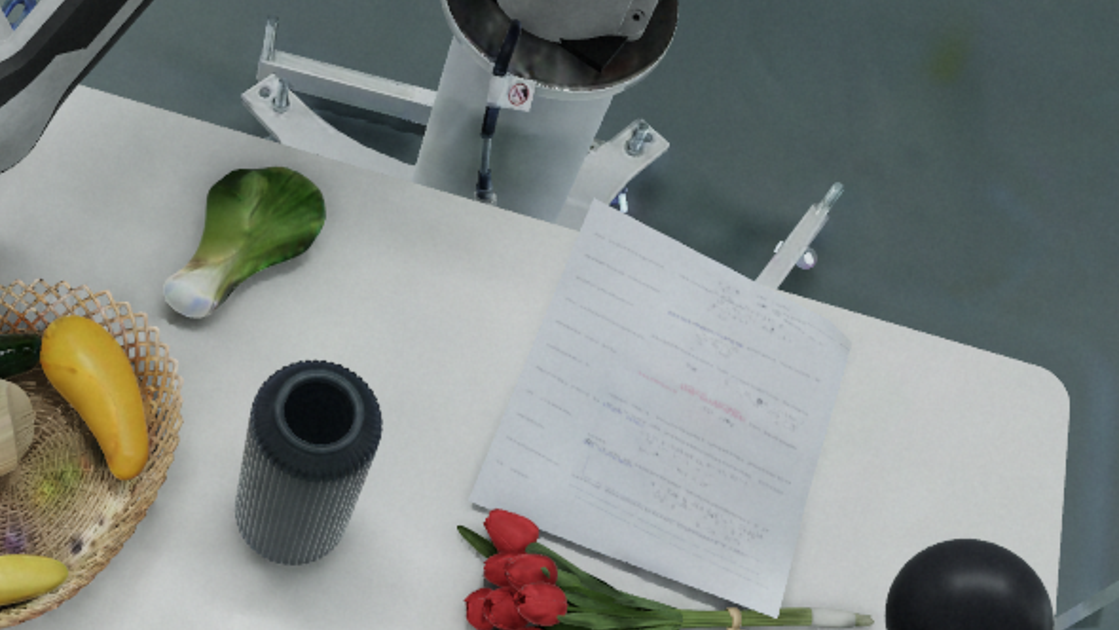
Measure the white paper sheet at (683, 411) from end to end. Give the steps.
True span ≈ 26.7 cm
Edges: (531, 349), (816, 466)
Span in the image = sqrt((816 - 531)^2 + (466 - 349)^2) = 308 px
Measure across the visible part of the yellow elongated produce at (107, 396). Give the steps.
True span ≈ 13.8 cm
Edges: (55, 319), (147, 455)
Span in the image = sqrt((147 - 55)^2 + (455 - 319)^2) = 164 px
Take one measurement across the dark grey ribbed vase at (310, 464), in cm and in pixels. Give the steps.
True span ≈ 9.2 cm
Edges: (244, 442), (363, 482)
Span in the image = sqrt((363 - 244)^2 + (482 - 442)^2) = 126 px
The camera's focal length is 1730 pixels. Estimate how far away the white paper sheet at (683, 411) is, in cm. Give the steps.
Distance = focal length * true span / span in the image = 1730 * 26.7 / 308 = 150.0 cm
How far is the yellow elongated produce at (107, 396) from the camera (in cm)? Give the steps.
Distance = focal length * true span / span in the image = 1730 * 13.8 / 164 = 145.6 cm
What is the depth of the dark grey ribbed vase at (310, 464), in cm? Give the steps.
Distance = focal length * true span / span in the image = 1730 * 9.2 / 126 = 126.3 cm
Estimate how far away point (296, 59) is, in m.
2.42
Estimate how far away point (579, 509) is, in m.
1.45
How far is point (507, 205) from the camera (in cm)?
190.4
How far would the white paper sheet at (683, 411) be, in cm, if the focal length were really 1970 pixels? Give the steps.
Distance = focal length * true span / span in the image = 1970 * 26.7 / 308 = 170.8 cm
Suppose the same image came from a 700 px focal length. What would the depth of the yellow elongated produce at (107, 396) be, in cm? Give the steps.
Distance = focal length * true span / span in the image = 700 * 13.8 / 164 = 58.9 cm
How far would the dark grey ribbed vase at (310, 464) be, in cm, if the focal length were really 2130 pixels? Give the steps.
Distance = focal length * true span / span in the image = 2130 * 9.2 / 126 = 155.5 cm
